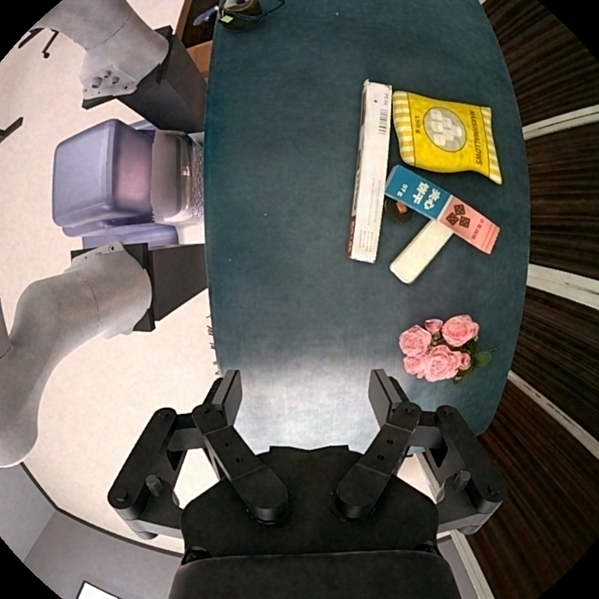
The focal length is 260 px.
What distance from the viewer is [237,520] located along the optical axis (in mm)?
57

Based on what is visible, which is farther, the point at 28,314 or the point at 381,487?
the point at 28,314

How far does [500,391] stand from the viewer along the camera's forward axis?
53.8cm

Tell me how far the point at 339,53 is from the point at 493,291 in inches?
23.09

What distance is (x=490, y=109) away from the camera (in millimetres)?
354

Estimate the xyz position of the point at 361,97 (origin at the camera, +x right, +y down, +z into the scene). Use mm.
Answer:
(113, -368, 373)

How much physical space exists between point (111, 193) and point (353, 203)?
17.75 inches

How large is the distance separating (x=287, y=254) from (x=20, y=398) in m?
0.434

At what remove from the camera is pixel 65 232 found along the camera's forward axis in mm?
455

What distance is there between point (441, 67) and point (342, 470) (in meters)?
0.682

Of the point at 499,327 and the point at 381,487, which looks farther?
the point at 499,327

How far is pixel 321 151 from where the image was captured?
400 millimetres

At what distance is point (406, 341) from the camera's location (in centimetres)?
43.1

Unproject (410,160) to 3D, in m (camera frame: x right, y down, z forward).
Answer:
(0.192, -0.241, 0.384)

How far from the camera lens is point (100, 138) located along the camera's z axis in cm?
34.2

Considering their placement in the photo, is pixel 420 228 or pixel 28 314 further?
pixel 420 228

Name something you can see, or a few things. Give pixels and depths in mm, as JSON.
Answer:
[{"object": "pink rose bouquet", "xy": [443, 352], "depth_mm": 406}, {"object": "yellow marshmallow bag", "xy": [455, 139], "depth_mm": 355}, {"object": "long white carton", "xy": [369, 215], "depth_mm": 392}]

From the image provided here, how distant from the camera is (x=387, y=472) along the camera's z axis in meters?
0.069
